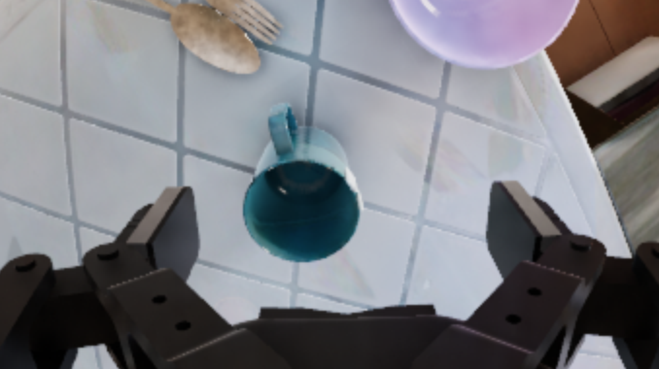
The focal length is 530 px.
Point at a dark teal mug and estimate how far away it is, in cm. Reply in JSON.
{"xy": [300, 191], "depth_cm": 46.7}
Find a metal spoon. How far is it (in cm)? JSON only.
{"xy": [208, 32], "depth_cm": 41.5}
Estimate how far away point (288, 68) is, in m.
0.431
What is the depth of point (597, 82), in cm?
112.3
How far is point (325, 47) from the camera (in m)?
0.425
